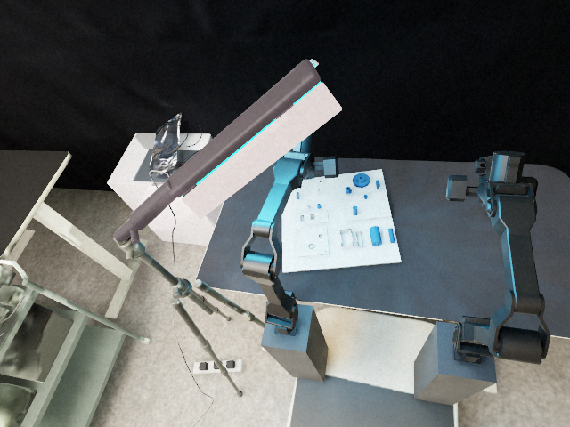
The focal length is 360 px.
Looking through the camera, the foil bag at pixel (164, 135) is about 1.87 metres away.
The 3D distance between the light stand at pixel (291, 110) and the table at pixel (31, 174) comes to 1.61 metres.
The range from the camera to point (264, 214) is 0.79 metres.
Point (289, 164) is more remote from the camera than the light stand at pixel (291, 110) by 0.25 metres.
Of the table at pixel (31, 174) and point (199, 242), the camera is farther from point (199, 242).
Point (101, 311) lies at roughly 2.24 metres from the camera.
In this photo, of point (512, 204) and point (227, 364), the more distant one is point (227, 364).
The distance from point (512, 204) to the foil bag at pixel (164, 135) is 1.64 metres.
